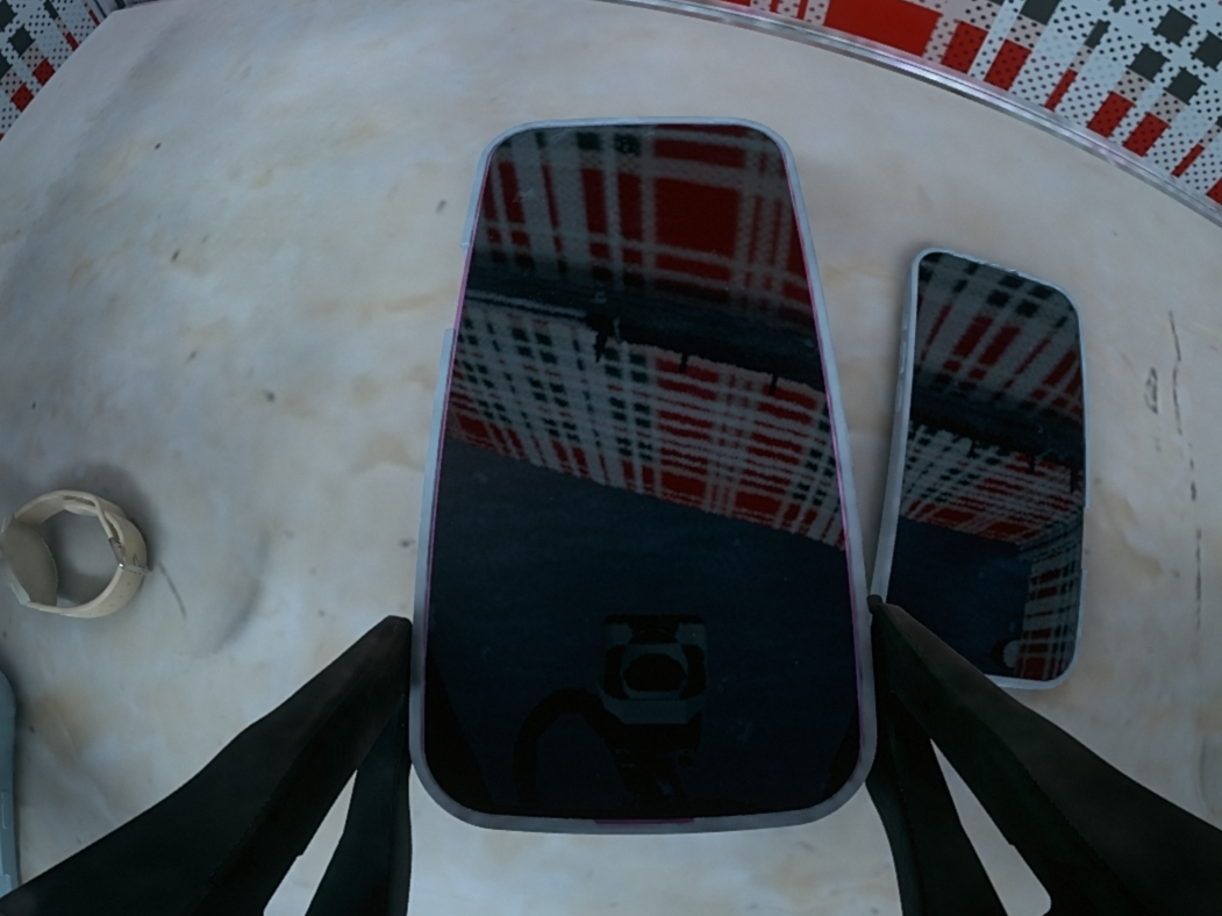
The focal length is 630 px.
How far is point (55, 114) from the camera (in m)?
0.258
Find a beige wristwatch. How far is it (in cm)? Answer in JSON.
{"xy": [33, 569], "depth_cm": 14.8}
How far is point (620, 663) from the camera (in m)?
0.093
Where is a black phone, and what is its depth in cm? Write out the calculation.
Position in the image: (688, 546)
Opposite edges: (437, 473), (840, 473)
Span in pixels = 840 - 437 = 403 px
Physical span: about 7.0 cm
Distance = focal length * physical span / span in pixels = 630 * 7.0 / 403 = 10.9 cm
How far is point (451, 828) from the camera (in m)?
0.150
